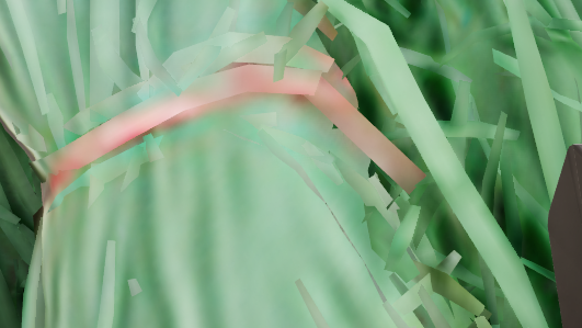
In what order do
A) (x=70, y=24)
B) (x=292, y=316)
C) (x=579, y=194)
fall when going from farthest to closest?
(x=70, y=24), (x=292, y=316), (x=579, y=194)

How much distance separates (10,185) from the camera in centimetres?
25.8

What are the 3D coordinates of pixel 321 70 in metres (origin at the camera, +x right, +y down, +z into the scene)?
(0.007, -0.022, 0.191)

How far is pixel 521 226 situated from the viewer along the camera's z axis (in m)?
0.19

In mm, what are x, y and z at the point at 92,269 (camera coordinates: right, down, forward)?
(-45, 24, 183)

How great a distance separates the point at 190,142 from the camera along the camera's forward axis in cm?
18.3

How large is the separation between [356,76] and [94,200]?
70 mm

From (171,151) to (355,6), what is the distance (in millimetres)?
56

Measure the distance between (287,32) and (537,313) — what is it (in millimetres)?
85

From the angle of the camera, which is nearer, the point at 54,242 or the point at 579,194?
the point at 579,194

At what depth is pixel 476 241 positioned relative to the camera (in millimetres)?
180

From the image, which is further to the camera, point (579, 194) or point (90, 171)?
point (90, 171)

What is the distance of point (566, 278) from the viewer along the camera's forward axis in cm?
9.9

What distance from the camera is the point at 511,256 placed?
180 millimetres

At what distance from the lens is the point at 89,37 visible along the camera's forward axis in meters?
0.20

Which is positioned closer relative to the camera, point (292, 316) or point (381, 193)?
point (292, 316)

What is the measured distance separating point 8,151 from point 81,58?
0.07 metres

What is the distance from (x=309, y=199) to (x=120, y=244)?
0.04 metres

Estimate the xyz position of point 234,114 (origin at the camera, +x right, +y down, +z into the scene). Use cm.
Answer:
(-1.3, -1.1, 18.6)

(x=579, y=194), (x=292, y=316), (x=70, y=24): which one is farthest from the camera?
(x=70, y=24)

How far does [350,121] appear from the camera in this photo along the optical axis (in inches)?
7.59

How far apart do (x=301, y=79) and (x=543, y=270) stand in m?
0.07

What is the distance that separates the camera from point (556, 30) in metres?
0.18
